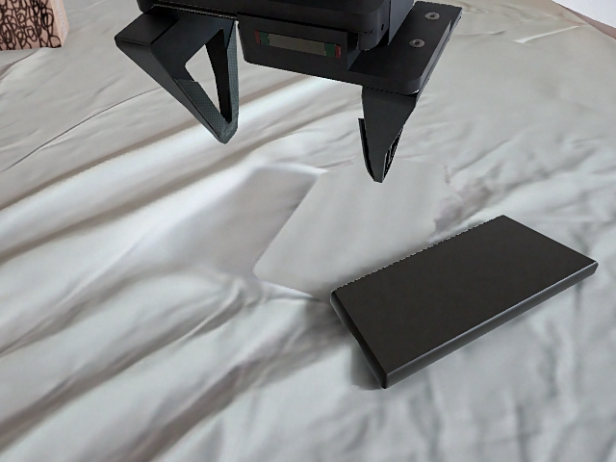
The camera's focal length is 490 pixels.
The point at (159, 75) lies at roughly 23 cm from the camera.
Looking at the point at (208, 46) and the flat black slab at (500, 271), the camera sits closer to the point at (208, 46).
Checking the point at (370, 38) against the point at (395, 329), the farther from the camera turns out to be the point at (395, 329).
The nearer to the camera, of the point at (181, 74) and the point at (303, 41), is the point at (303, 41).
In camera coordinates, the point at (417, 44) has a depth of 18 cm.
